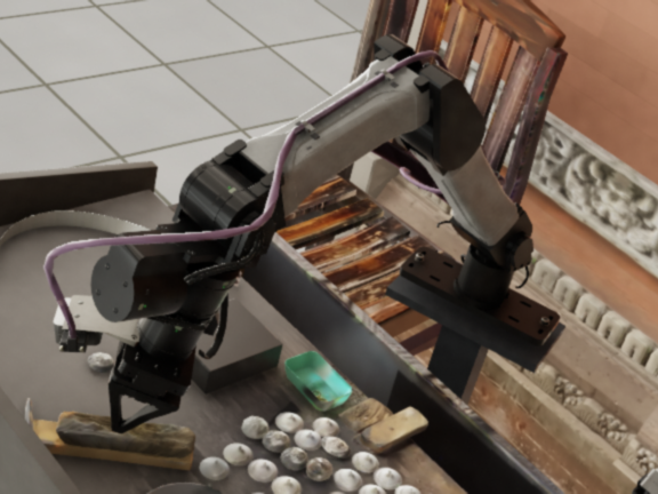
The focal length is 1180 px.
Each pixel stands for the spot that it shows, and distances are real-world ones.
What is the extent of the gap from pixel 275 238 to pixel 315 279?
93mm

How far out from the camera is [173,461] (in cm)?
116.4

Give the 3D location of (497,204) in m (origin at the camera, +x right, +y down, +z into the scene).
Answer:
(0.187, -0.047, 1.308)

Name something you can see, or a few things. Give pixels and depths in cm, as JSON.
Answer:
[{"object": "green plastic container", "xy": [323, 379], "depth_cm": 132.1}, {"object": "light wooden block", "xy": [391, 428], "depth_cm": 127.1}, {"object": "thin silver metal strip", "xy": [107, 224], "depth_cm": 145.6}]

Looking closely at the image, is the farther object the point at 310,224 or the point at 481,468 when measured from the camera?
the point at 310,224

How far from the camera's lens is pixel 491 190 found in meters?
1.28

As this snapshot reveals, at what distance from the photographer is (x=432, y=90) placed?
3.539 ft

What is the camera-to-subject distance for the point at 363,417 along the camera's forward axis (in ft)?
4.21

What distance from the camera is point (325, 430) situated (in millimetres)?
1252

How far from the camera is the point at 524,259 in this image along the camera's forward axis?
4.547ft

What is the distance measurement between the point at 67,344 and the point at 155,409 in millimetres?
101

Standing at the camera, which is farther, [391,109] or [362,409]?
[362,409]

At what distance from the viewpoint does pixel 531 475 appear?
4.277 ft

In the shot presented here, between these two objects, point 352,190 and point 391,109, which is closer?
point 391,109

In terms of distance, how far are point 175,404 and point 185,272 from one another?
141 millimetres

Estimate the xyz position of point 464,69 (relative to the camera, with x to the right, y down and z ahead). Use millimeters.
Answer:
(250, -328, 2180)

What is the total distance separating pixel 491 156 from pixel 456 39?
0.735 ft

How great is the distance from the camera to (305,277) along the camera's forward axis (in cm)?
152.8
